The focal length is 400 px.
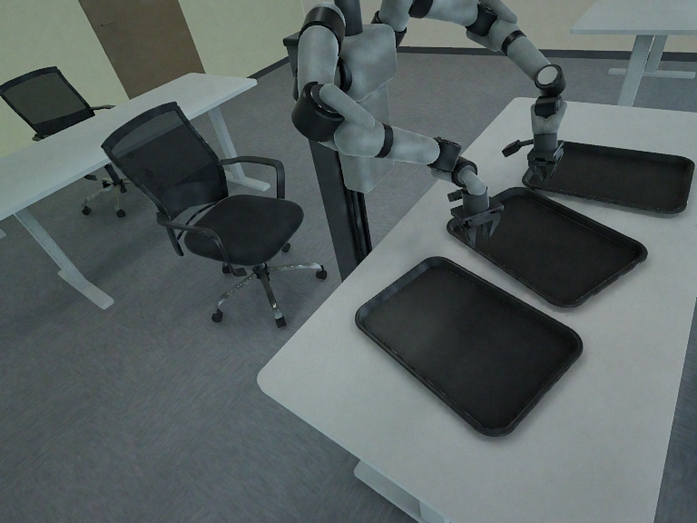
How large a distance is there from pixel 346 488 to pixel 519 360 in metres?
0.875

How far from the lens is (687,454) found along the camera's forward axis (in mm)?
1288

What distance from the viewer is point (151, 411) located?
5.641 ft

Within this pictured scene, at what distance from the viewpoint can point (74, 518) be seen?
1445 mm

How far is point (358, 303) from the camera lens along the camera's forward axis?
100.4 cm

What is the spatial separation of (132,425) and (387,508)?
1103 mm

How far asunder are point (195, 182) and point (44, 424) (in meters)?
1.253

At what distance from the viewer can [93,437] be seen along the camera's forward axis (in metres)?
1.673

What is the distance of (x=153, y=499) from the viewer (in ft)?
4.750

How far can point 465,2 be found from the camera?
106.1cm

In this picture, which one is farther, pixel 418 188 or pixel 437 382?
pixel 418 188

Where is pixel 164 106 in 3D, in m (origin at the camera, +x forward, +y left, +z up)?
(1.795, 0.819, 0.690)

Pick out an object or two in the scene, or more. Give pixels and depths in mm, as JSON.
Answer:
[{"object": "black tray", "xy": [467, 341], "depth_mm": 868}, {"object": "office chair", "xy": [182, 159], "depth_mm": 1854}]

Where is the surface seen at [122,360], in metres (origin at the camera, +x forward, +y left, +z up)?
(1.960, 1.102, -0.479)

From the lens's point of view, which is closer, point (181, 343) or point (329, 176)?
point (329, 176)

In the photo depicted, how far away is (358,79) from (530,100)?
1074 millimetres

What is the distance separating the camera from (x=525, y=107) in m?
1.649
